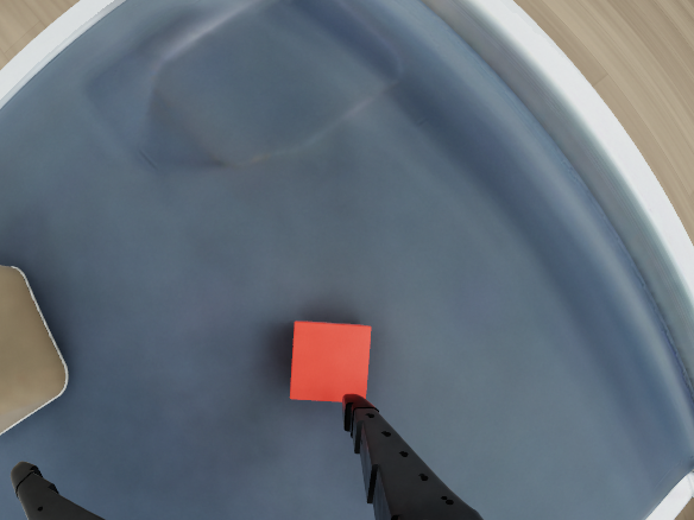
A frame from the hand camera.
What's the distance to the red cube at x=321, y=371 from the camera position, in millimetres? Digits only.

160

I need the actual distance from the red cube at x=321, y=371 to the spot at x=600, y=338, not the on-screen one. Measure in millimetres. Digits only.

155

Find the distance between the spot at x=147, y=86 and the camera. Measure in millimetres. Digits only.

198

